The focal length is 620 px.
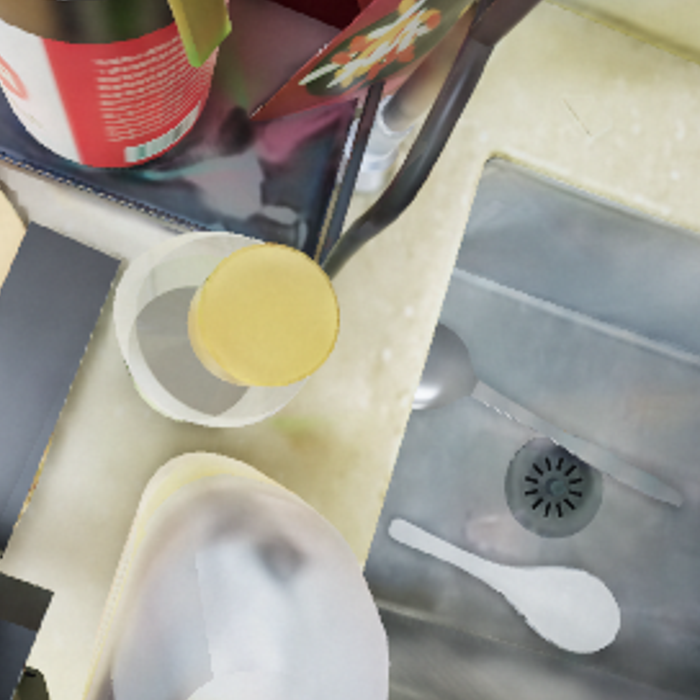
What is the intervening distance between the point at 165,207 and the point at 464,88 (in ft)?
0.573

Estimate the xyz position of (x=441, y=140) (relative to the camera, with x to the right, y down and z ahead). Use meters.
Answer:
(0.024, -0.068, 0.219)

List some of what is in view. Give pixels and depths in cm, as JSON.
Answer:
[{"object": "black handled knife", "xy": [55, 299], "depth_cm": 31.4}, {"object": "large plastic oil jug", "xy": [194, 600], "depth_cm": 16.3}]

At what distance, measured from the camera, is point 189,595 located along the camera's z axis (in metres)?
0.165

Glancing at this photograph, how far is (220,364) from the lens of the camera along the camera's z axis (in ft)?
0.462

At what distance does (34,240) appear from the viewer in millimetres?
312

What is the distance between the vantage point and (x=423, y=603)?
25.46 inches

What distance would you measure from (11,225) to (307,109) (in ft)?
0.582

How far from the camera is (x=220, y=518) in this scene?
194 millimetres

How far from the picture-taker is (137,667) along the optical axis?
0.163m

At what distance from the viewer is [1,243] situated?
0.308 m

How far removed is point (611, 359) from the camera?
0.738 metres

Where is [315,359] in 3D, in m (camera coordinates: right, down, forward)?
(-0.012, 0.002, 0.148)

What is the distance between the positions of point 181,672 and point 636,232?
45.7 cm
